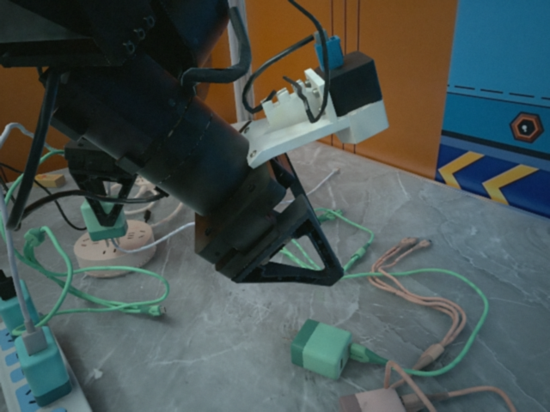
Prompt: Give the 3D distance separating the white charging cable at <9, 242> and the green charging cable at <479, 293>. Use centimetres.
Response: 40.8 cm.

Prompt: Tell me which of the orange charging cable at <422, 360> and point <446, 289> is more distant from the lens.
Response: Point <446, 289>.

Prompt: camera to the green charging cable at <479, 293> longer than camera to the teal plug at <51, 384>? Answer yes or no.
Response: Yes.

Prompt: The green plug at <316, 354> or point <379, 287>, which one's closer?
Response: The green plug at <316, 354>.

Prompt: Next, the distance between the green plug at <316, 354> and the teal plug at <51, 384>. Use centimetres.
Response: 21.2 cm.

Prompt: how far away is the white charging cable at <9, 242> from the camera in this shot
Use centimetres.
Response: 26.7 cm.

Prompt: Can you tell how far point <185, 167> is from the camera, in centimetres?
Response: 22.9 cm.

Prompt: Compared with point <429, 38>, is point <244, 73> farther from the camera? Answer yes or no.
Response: No.

